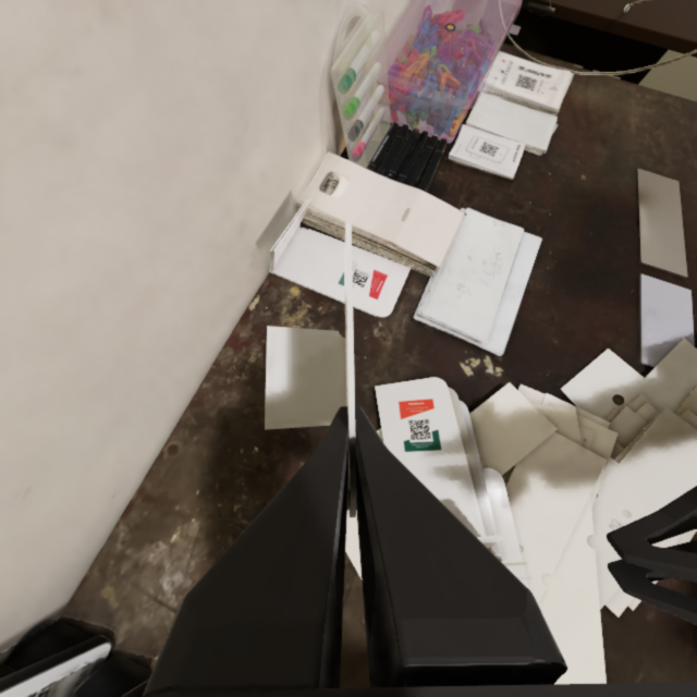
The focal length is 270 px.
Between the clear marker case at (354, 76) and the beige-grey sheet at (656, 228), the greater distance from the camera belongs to the beige-grey sheet.
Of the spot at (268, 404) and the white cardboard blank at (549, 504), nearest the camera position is the spot at (268, 404).
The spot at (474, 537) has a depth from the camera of 0.04 metres.
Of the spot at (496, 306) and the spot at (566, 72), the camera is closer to the spot at (496, 306).
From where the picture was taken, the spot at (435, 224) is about 0.42 metres away.
